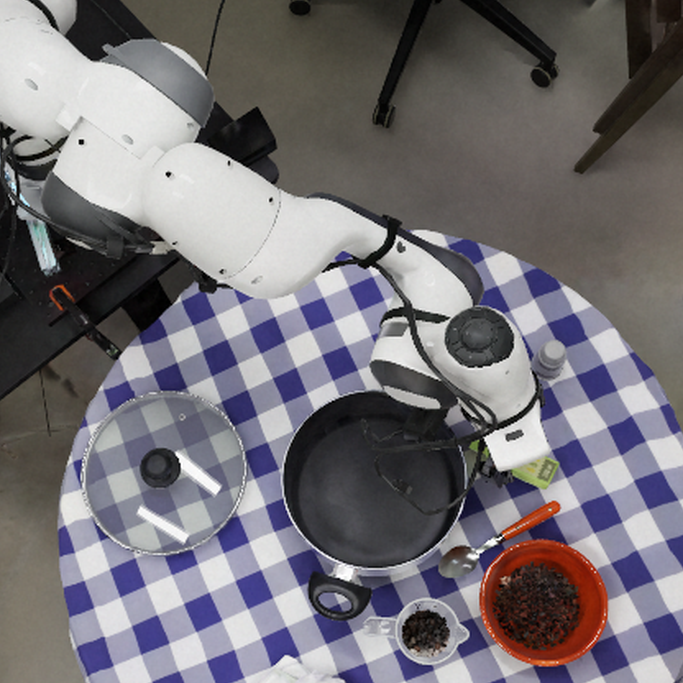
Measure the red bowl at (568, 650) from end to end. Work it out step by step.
True size ≈ 16.5 cm
Endpoints: (479, 603), (608, 603)
Size in the image = 608 - 479 = 129 px
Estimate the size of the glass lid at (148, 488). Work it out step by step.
True size ≈ 24.8 cm
Endpoints: (104, 533), (223, 413)
Size in the image = √((223 - 104)² + (533 - 413)²) = 169 px
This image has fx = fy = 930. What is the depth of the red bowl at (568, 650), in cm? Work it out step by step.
Depth = focal length · true size / size in the image = 930 · 16.5 / 129 = 119.0 cm
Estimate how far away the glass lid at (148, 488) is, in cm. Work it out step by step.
Depth = focal length · true size / size in the image = 930 · 24.8 / 169 = 136.5 cm
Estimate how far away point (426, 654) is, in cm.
123.6
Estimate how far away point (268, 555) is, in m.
1.333
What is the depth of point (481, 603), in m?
1.227
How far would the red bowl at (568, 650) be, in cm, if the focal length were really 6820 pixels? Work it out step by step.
Depth = focal length · true size / size in the image = 6820 · 16.5 / 129 = 872.3 cm
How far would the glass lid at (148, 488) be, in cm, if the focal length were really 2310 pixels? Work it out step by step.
Depth = focal length · true size / size in the image = 2310 · 24.8 / 169 = 339.0 cm
